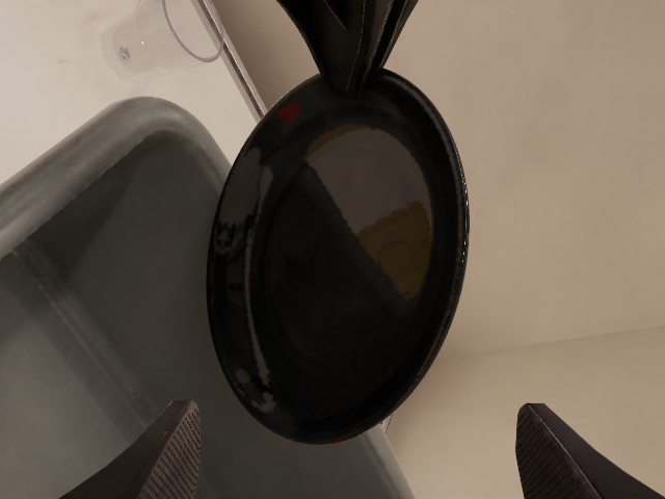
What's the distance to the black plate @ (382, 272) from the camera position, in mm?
290mm.
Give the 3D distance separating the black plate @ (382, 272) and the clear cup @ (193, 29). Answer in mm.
358mm.
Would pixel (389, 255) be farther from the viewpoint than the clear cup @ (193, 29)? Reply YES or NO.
NO.
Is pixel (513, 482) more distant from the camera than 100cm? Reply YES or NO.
NO.
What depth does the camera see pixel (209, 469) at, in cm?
52.7cm.
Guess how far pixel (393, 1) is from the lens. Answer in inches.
10.1in.
